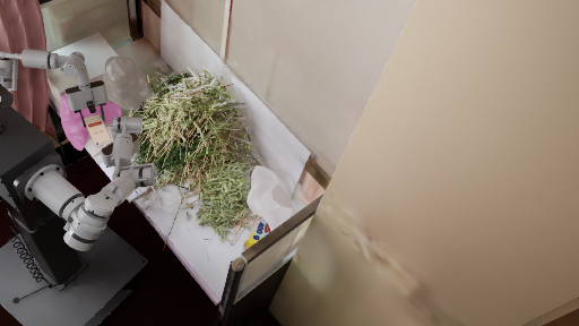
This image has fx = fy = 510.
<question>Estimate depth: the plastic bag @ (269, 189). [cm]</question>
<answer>222</answer>
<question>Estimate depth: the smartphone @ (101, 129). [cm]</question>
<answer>226</answer>
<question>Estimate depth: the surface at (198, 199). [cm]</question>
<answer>228</answer>
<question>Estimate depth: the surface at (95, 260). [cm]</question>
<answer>251</answer>
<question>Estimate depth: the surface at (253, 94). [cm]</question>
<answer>220</answer>
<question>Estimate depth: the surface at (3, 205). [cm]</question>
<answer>287</answer>
